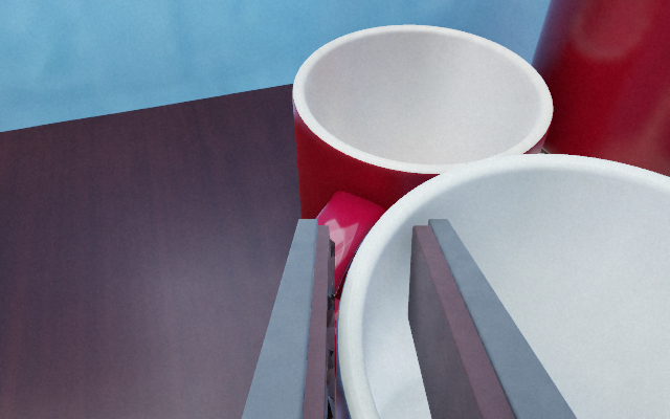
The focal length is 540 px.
The scene depth at the spot at pixel (302,289) is 7 cm.
The distance between the lens and the spot at pixel (395,145) is 23 cm.
The photo places the spot at pixel (51,413) at a depth of 24 cm.
Going straight from the spot at pixel (302,289) to the spot at pixel (395,145) covers 17 cm.
